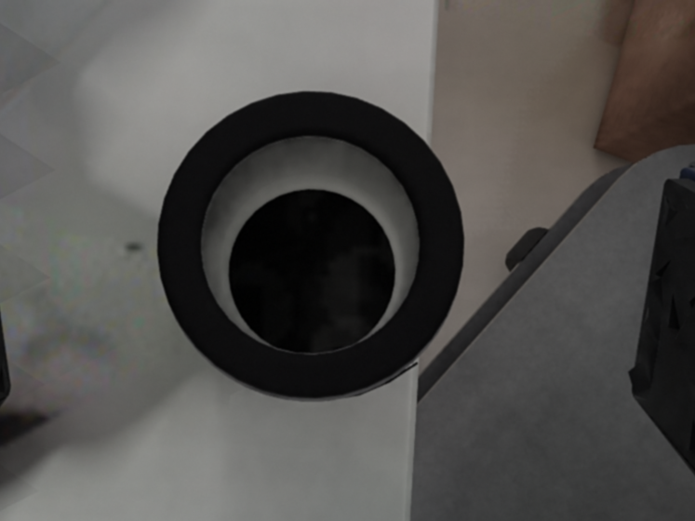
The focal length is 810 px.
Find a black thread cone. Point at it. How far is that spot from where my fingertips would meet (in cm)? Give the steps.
Where the fingertips would meet: at (318, 290), depth ≈ 9.0 cm
Black thread cone: at (201, 244), depth ≈ 7.5 cm
Forward = object depth - fingertip depth = 7.5 - 9.0 = -1.5 cm
Right of the fingertips ≈ -1.1 cm
Down from the fingertips ≈ -0.4 cm
Straight-line distance = √(forward² + right² + down²) = √((-1.5)² + (-1.1)² + (-0.4)²) = 1.9 cm
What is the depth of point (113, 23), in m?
0.19
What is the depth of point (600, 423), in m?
0.61
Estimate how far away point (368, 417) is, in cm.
18.7
